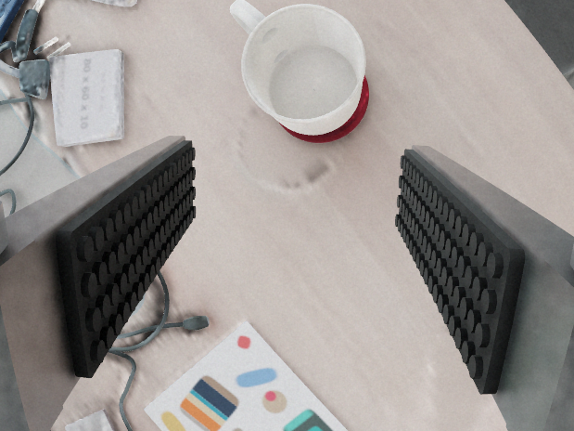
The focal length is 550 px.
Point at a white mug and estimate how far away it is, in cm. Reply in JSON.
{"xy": [315, 45], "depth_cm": 44.8}
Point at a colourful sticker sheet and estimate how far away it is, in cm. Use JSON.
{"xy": [239, 408], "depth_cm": 50.5}
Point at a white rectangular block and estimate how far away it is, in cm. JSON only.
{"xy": [102, 99], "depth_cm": 48.1}
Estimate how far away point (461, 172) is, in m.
0.10
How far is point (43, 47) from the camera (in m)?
0.49
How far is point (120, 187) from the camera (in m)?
0.08
